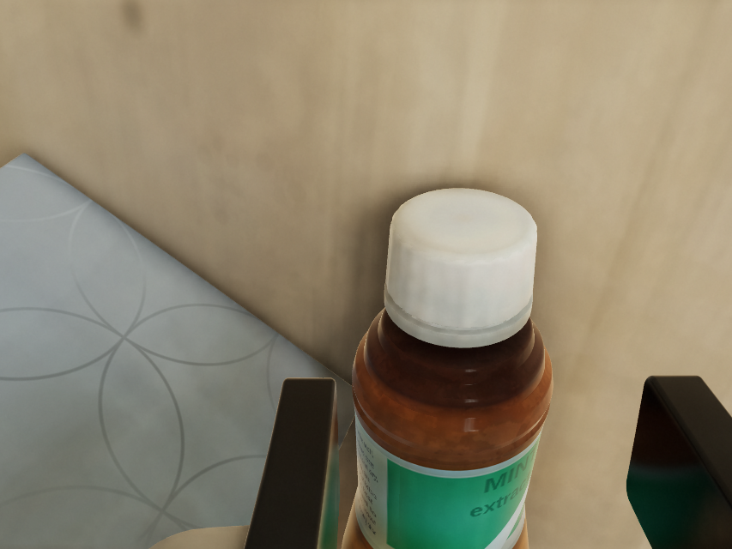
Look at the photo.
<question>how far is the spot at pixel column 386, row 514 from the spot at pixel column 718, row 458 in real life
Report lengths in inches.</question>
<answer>roughly 4 in</answer>
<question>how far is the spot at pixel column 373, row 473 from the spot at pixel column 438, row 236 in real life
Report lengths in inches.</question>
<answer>roughly 2 in</answer>
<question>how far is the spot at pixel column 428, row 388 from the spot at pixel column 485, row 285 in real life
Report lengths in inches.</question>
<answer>roughly 1 in</answer>
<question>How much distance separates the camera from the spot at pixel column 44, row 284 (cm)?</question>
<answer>roughly 17 cm</answer>
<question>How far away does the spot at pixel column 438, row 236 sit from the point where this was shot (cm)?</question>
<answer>roughly 13 cm</answer>
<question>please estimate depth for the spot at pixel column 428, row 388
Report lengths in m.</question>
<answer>roughly 0.14 m</answer>
